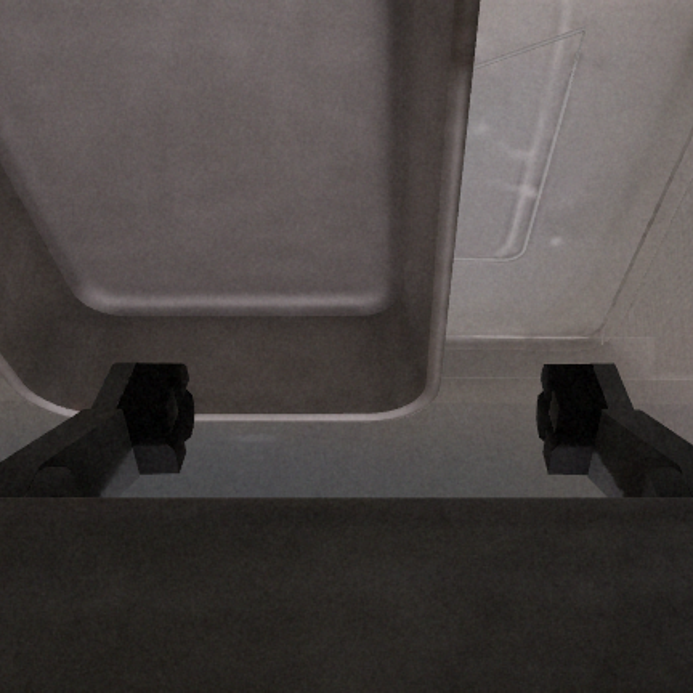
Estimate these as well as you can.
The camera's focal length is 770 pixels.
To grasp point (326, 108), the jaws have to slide left.
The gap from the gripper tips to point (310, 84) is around 0.14 m.
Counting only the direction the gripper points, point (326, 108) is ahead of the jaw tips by 0.14 m.
